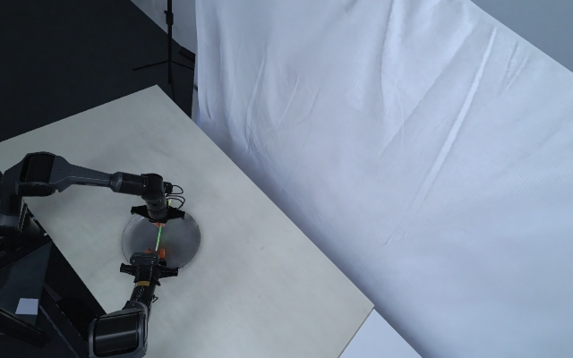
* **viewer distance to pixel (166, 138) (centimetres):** 141.8
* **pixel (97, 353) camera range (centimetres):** 61.4
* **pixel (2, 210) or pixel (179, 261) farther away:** pixel (179, 261)
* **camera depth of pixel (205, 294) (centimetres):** 111.3
